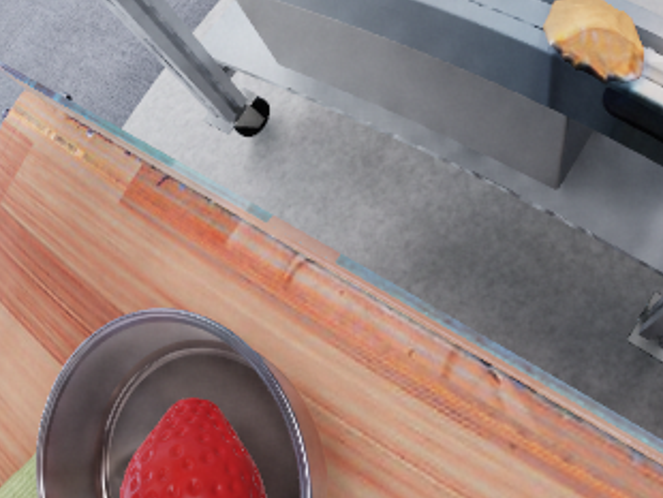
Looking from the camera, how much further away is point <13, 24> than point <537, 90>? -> 1001 mm
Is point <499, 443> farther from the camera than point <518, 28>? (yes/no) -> no
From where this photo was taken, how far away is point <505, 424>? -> 153 mm
